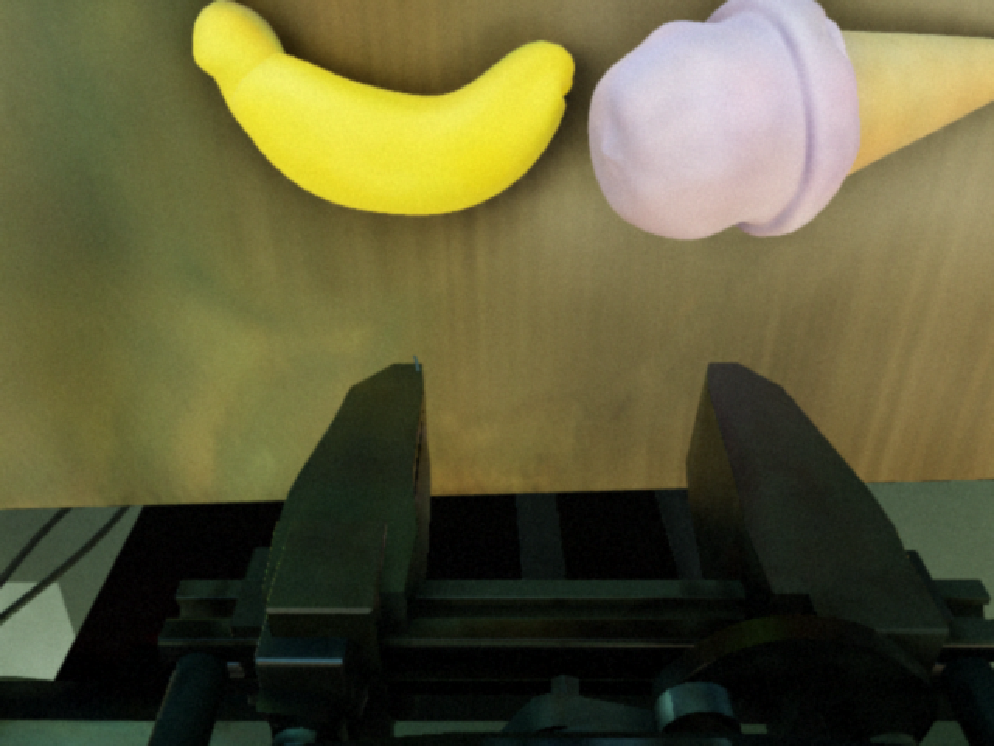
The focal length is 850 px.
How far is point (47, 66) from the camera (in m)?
0.16
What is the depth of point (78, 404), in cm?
20.3
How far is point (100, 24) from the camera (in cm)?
15.7
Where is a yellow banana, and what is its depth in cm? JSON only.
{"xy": [407, 174], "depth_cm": 15.3}
